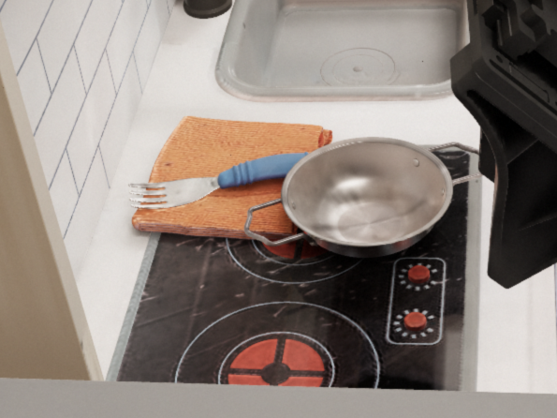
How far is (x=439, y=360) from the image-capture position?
69.4 centimetres

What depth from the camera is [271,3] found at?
105.7 centimetres

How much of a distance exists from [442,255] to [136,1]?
29.0 centimetres

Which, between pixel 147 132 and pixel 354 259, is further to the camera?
pixel 147 132

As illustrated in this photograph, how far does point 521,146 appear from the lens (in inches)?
19.08

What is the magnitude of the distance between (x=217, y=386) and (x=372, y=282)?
365 mm

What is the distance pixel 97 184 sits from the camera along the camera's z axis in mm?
816

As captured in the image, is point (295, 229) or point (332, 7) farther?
point (332, 7)

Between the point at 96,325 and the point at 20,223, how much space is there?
24.2 centimetres

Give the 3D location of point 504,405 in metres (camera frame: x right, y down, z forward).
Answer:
(0.063, 0.054, 0.369)

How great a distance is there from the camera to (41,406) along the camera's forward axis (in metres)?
0.387

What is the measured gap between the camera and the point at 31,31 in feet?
2.298

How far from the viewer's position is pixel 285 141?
833mm

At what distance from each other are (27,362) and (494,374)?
0.251 m

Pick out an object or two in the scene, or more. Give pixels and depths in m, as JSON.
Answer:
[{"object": "round metal pan", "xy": [389, 195], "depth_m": 0.795}, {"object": "blue-handled fork", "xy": [254, 170], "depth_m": 0.800}]

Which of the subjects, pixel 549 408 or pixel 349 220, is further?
pixel 349 220

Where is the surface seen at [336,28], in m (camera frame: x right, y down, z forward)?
(0.047, -0.145, 1.068)

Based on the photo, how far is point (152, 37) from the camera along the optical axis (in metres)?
0.939
